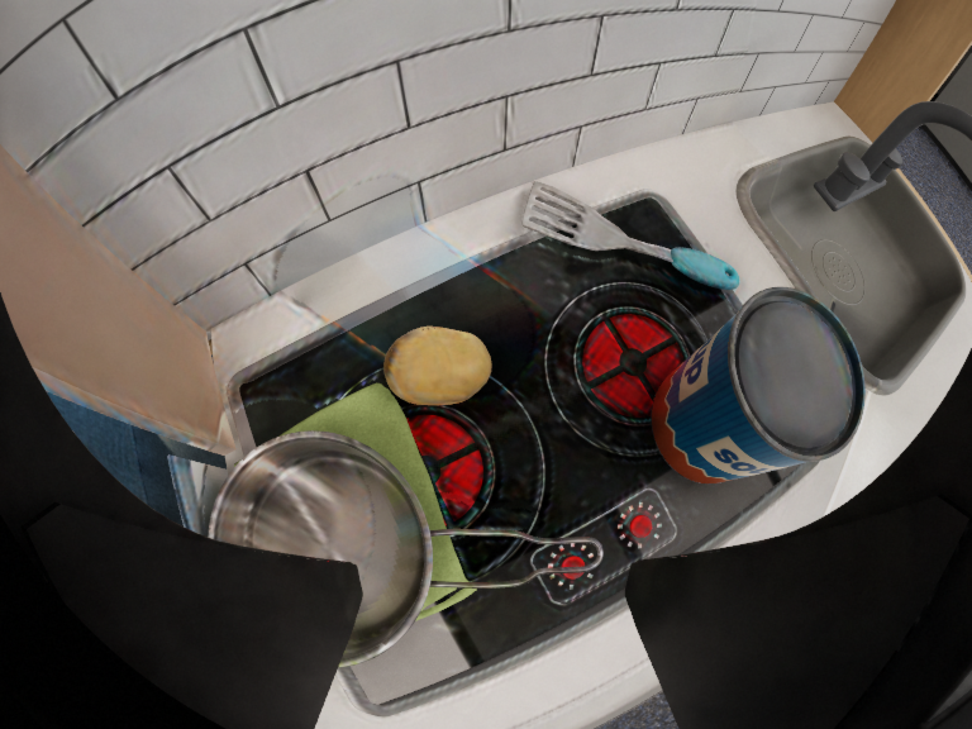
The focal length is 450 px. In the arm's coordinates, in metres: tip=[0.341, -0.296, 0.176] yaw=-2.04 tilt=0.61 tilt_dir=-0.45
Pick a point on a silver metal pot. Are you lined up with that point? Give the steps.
Silver metal pot: pixel (319, 509)
Spot straight below the gripper: (492, 553)
Error right in the image ≈ -0.080 m
Error up in the image ≈ 0.017 m
Image right, in the arm's axes = (cos(yaw), sin(yaw)) = (cos(-2.04), sin(-2.04)) = (-0.452, -0.892)
Image up, in the arm's axes = (-sin(yaw), cos(yaw)) = (0.892, -0.452)
Move = error right × image right + error up × image up = -0.080 × (-0.452, -0.892) + 0.017 × (0.892, -0.452) = (0.051, 0.064) m
New position = tip + move = (0.341, -0.296) + (0.051, 0.064) = (0.392, -0.232) m
Distance to move = √(0.051² + 0.064²) = 0.082 m
Lined up (within 0.02 m)? 0.082 ≥ 0.02, so no
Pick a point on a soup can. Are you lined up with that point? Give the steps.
Soup can: pixel (700, 415)
Spot straight below the gripper: (492, 553)
Error right in the image ≈ 0.078 m
Error up in the image ≈ 0.051 m
Image right, in the arm's axes = (cos(yaw), sin(yaw)) = (cos(-2.04), sin(-2.04)) = (-0.452, -0.892)
Image up, in the arm's axes = (-sin(yaw), cos(yaw)) = (0.892, -0.452)
Move = error right × image right + error up × image up = 0.078 × (-0.452, -0.892) + 0.051 × (0.892, -0.452) = (0.010, -0.093) m
New position = tip + move = (0.341, -0.296) + (0.010, -0.093) = (0.351, -0.389) m
Distance to move = √(0.010² + (-0.093)²) = 0.094 m
Lined up (within 0.02 m)? 0.094 ≥ 0.02, so no
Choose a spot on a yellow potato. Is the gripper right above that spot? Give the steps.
Yellow potato: pixel (461, 367)
Spot straight below the gripper: (492, 553)
Error right in the image ≈ -0.013 m
Error up in the image ≈ 0.079 m
Image right, in the arm's axes = (cos(yaw), sin(yaw)) = (cos(-2.04), sin(-2.04)) = (-0.452, -0.892)
Image up, in the arm's axes = (-sin(yaw), cos(yaw)) = (0.892, -0.452)
Move = error right × image right + error up × image up = -0.013 × (-0.452, -0.892) + 0.079 × (0.892, -0.452) = (0.076, -0.024) m
New position = tip + move = (0.341, -0.296) + (0.076, -0.024) = (0.417, -0.320) m
Distance to move = √(0.076² + (-0.024)²) = 0.080 m
Lined up (within 0.02 m)? 0.080 ≥ 0.02, so no
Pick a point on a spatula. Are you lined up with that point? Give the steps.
Spatula: pixel (686, 262)
Spot straight below the gripper: (492, 553)
Error right in the image ≈ 0.107 m
Error up in the image ≈ 0.144 m
Image right, in the arm's axes = (cos(yaw), sin(yaw)) = (cos(-2.04), sin(-2.04)) = (-0.452, -0.892)
Image up, in the arm's axes = (-sin(yaw), cos(yaw)) = (0.892, -0.452)
Move = error right × image right + error up × image up = 0.107 × (-0.452, -0.892) + 0.144 × (0.892, -0.452) = (0.080, -0.161) m
New position = tip + move = (0.341, -0.296) + (0.080, -0.161) = (0.421, -0.457) m
Distance to move = √(0.080² + (-0.161)²) = 0.180 m
Lined up (within 0.02 m)? 0.180 ≥ 0.02, so no
